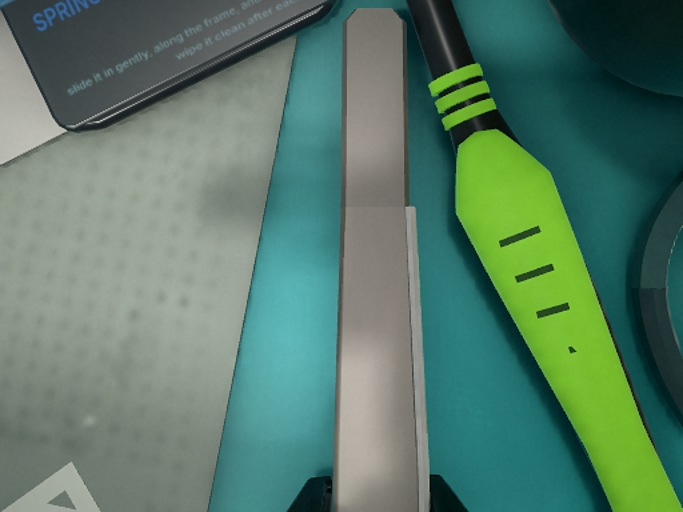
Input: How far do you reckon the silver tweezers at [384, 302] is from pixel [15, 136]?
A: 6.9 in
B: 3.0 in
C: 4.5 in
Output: B
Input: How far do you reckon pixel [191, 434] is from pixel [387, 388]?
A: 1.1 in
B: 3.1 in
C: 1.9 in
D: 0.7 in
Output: C
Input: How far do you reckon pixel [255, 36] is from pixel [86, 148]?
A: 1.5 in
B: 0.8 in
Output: A
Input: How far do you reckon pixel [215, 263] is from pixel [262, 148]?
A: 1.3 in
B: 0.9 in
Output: B
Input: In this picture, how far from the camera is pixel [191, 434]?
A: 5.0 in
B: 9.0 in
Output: A
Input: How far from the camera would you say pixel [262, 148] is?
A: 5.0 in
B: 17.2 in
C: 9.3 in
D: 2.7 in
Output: A
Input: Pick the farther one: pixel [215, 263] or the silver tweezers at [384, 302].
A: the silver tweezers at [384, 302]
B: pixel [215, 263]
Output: B
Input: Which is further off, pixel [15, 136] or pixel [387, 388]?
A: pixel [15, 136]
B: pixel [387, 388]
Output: A
